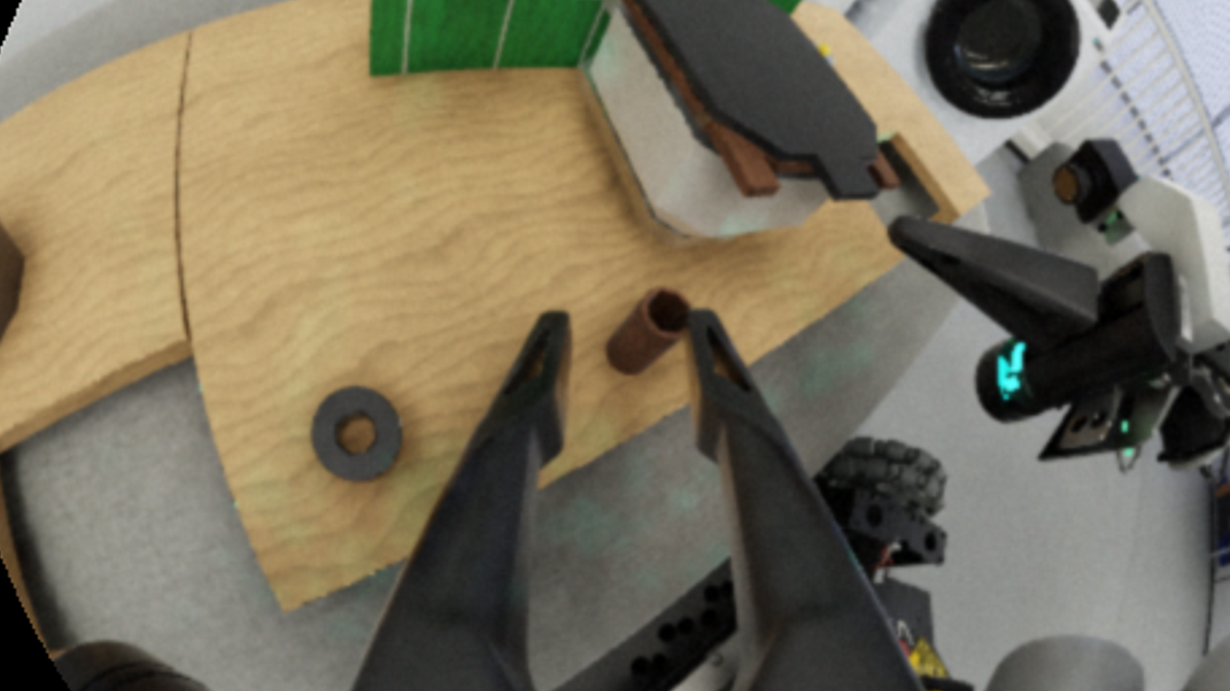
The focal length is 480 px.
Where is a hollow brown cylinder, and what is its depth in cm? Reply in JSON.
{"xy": [648, 327], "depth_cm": 12.1}
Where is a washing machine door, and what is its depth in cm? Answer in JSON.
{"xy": [1002, 49], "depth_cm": 84.1}
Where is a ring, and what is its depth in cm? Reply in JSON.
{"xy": [378, 460], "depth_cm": 9.9}
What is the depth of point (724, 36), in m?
0.129
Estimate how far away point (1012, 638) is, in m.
0.606
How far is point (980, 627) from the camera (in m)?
0.590
